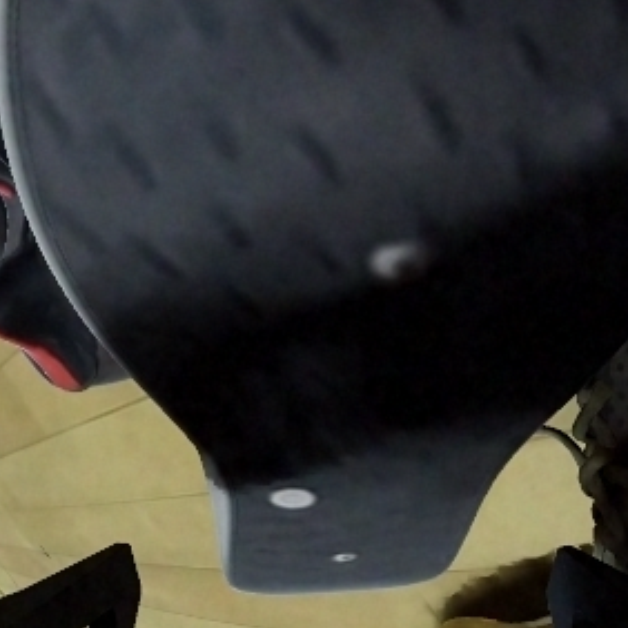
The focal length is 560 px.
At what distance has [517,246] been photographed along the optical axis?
0.072 metres

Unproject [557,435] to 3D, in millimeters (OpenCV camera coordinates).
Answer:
(58, 28, 121)

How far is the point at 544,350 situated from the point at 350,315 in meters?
0.035

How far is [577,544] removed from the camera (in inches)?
7.12

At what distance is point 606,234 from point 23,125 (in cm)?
7.8

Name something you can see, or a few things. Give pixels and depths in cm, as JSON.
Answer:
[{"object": "upturned black soled shoe", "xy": [484, 116], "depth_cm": 5.9}]

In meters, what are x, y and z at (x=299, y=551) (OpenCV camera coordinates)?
(-0.005, 0.070, 0.154)

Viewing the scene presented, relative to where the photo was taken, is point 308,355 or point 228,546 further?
point 228,546

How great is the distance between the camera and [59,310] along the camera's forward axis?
0.669 ft

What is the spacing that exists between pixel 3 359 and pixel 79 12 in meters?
0.363

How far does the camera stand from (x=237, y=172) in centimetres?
6.3

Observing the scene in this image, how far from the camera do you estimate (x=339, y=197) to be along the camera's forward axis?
0.066 meters

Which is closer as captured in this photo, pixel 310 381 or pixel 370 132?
pixel 370 132

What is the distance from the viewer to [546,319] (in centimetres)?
8.2

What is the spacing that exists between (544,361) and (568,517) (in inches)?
4.75

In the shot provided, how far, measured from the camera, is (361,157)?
0.062m

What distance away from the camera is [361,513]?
0.449 ft

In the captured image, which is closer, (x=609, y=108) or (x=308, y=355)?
(x=609, y=108)
